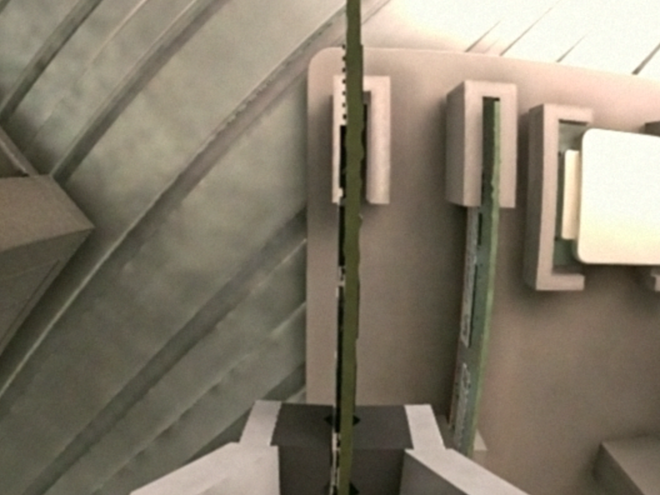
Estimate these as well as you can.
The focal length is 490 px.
the green ram stick located at (x=461, y=433) distance to camera: 14.2 cm
the silver cpu located at (x=639, y=215) distance to camera: 13.7 cm
the point at (x=575, y=400) distance to camera: 16.3 cm
